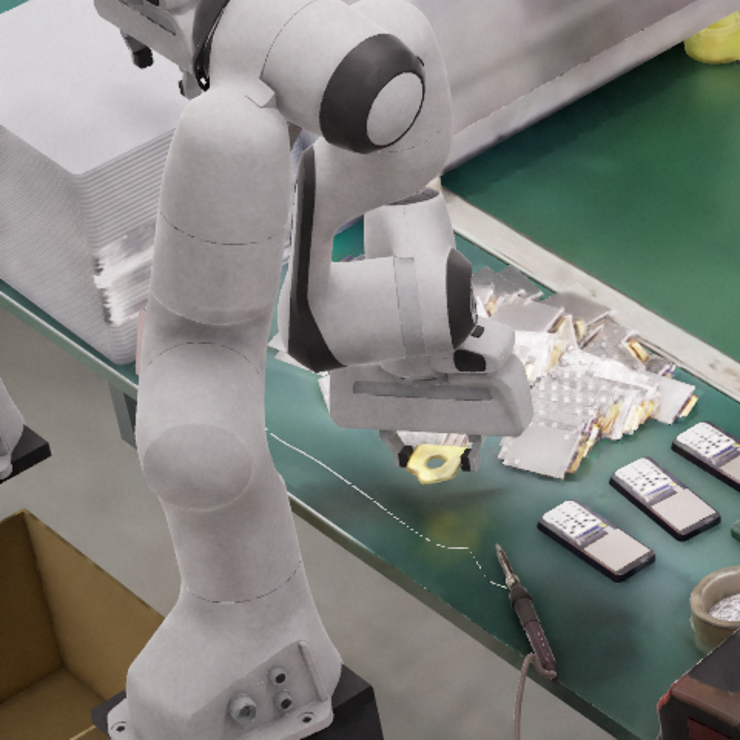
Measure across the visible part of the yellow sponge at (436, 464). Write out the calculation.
Real size ≈ 5.5 cm
Edges: (407, 463), (460, 465)
Apparent size = sqrt((460 - 407)^2 + (465 - 463)^2) = 53 px
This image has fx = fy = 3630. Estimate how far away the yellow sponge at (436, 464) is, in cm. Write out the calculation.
Depth = focal length * real size / apparent size = 3630 * 5.5 / 53 = 376.7 cm
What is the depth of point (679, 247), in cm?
390.4
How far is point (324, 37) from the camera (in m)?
2.999
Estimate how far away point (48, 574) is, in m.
4.530
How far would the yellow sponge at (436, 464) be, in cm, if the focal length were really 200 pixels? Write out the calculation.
Depth = focal length * real size / apparent size = 200 * 5.5 / 53 = 20.8 cm
